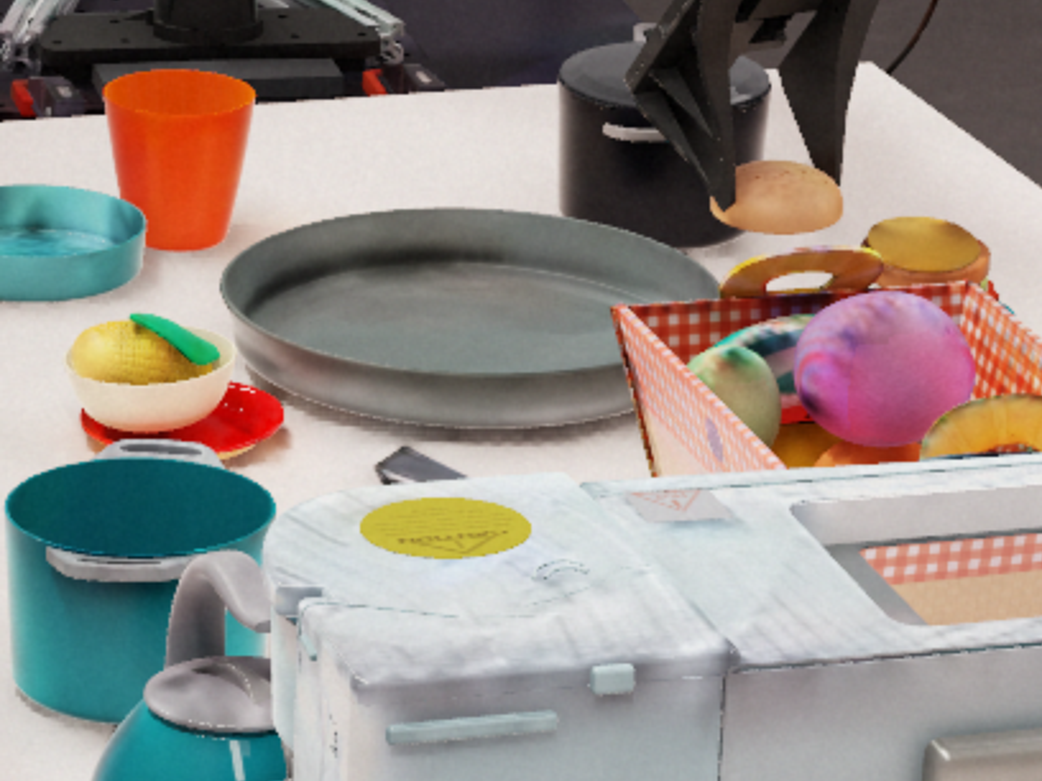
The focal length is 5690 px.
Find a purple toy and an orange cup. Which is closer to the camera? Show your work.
Purple toy: pixel (877, 363), depth ≈ 255.6 cm
Orange cup: pixel (185, 197), depth ≈ 293.3 cm
Compare the depths: 255.6 < 293.3
Answer: purple toy
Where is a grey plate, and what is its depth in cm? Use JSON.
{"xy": [491, 327], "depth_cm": 285.5}
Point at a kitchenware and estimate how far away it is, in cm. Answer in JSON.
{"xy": [218, 692], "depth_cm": 222.3}
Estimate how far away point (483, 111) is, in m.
3.21
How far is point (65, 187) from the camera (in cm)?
295.6
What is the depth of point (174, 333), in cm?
268.1
